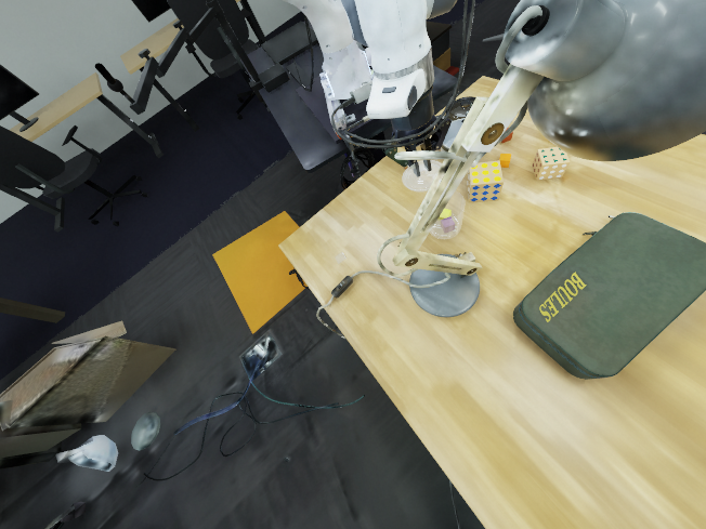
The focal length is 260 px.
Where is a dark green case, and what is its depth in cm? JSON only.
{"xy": [627, 292], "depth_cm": 43.0}
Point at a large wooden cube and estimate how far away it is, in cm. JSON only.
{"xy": [488, 183], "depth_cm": 61.2}
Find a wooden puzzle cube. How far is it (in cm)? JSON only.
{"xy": [545, 163], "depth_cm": 61.1}
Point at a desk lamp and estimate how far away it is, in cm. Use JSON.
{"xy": [662, 71], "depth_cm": 17.7}
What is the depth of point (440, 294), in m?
0.579
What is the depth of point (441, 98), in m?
2.040
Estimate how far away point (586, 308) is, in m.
0.435
